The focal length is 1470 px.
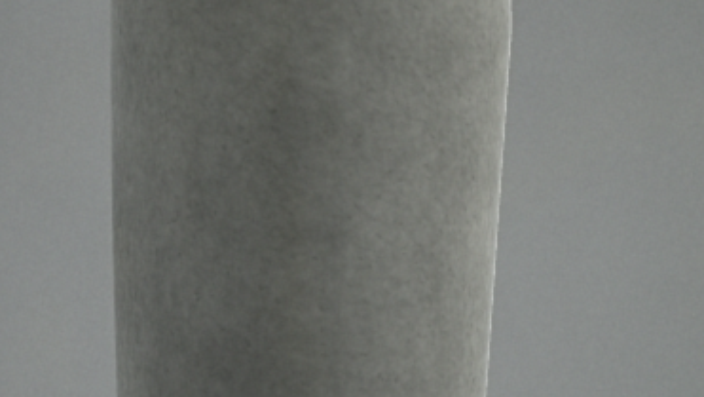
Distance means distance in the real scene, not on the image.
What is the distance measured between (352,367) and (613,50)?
35.6cm

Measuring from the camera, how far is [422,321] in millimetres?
126

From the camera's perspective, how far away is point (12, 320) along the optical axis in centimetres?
40.9

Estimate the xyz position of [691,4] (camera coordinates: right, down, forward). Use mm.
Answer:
(107, -62, 476)

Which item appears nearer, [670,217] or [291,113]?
[291,113]

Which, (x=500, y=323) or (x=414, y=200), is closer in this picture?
(x=414, y=200)

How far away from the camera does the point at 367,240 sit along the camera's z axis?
0.124 metres

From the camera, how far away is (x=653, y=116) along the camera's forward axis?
45.2 cm

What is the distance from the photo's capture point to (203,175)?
0.409 feet

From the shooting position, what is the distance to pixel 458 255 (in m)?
0.127

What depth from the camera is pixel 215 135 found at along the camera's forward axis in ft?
0.407

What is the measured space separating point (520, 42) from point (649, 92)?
4.2 centimetres

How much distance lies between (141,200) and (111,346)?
286 millimetres

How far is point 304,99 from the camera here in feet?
0.404

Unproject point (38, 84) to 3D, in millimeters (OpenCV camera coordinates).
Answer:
(-98, -36, 453)

